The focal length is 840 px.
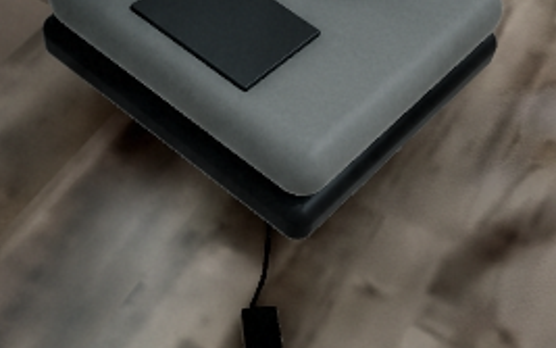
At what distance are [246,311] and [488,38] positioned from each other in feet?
1.845

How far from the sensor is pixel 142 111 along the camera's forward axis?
1.137 meters

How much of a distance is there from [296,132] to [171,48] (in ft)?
0.647

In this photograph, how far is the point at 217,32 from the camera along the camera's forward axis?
107.9 cm

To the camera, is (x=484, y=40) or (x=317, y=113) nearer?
(x=317, y=113)

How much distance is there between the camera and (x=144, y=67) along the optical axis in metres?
1.081

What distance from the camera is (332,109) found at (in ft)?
3.379

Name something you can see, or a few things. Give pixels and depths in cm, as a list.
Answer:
- black power adapter brick [261,338]: 102.9 cm

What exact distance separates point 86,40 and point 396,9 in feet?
1.378

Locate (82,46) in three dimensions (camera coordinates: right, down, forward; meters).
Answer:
(-0.265, -0.172, 1.171)

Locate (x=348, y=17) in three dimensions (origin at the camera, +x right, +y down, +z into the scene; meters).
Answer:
(0.095, -0.208, 1.133)

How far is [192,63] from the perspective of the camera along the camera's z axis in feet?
3.459

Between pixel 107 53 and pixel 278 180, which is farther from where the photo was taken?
pixel 107 53

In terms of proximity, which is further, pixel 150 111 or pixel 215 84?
pixel 150 111

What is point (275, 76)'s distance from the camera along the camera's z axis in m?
1.054

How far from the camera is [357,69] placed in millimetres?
1076

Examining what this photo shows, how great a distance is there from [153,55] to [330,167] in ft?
0.874

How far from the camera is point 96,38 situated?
1.118 m
